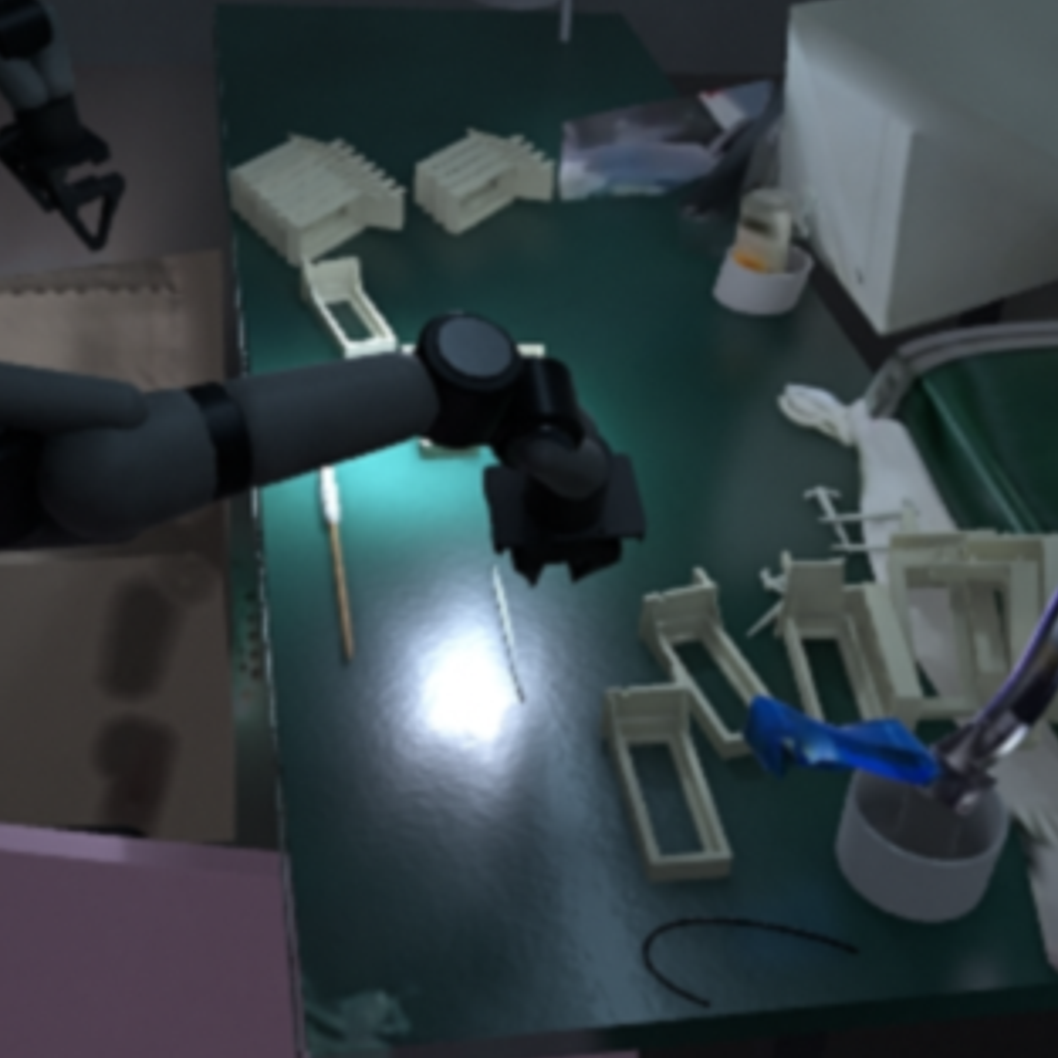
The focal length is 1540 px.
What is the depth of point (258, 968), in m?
1.21
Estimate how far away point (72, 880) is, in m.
1.19
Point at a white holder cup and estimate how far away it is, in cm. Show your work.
Pixel: (741, 285)
Edge pixels: (717, 278), (807, 278)
Size in the image = 807 - 717 = 90 px
Physical size ≈ 9.1 cm
Depth = focal length * physical size / size in the image = 1540 * 9.1 / 90 = 155.7 cm
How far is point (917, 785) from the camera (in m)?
0.94
